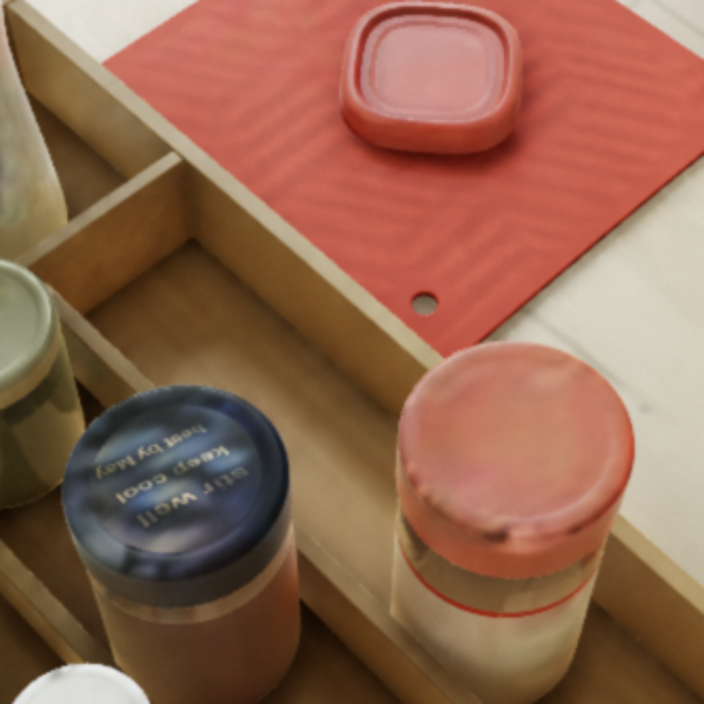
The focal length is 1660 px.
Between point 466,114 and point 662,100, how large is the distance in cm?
7.8

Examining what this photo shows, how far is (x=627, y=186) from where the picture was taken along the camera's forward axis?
23.60 inches

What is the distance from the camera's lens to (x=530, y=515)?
1.292 feet

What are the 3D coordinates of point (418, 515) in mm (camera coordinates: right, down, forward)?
(16, 40, 406)

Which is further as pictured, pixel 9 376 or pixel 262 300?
pixel 262 300

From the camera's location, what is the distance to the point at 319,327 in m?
0.55

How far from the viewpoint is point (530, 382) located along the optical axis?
41.4cm

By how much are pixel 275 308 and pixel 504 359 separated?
0.536ft

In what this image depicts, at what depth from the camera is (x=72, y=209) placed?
0.59 meters

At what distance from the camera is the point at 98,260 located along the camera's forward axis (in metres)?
0.55

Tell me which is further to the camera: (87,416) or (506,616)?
(87,416)

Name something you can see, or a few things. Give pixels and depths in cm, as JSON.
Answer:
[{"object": "grinder", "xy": [5, 182], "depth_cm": 53.1}, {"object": "jar", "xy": [194, 584], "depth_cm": 40.0}, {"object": "red lid", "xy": [393, 95], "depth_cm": 61.1}]

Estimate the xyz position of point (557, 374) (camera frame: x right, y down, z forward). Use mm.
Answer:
(51, 6, 415)

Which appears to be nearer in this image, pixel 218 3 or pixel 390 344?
pixel 390 344

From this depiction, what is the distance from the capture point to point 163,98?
0.62m

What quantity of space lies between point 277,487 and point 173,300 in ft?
0.56

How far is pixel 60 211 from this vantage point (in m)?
0.57

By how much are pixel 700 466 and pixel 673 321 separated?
5.7 cm
